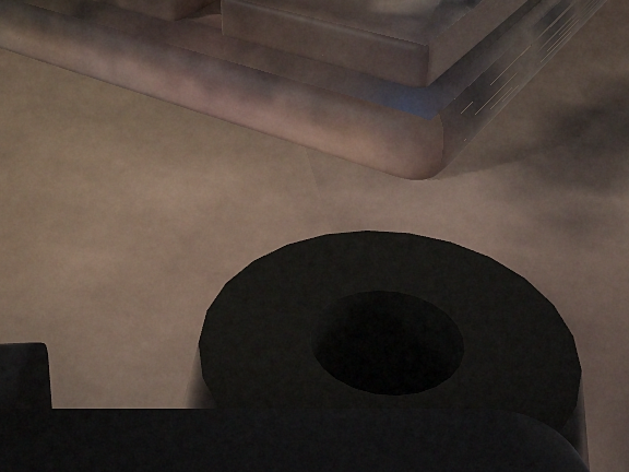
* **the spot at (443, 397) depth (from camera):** 4 inches.
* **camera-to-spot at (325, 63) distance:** 9 inches.
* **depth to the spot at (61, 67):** 11 inches.
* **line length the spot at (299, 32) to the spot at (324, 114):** 1 inch.
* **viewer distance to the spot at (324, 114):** 9 inches.
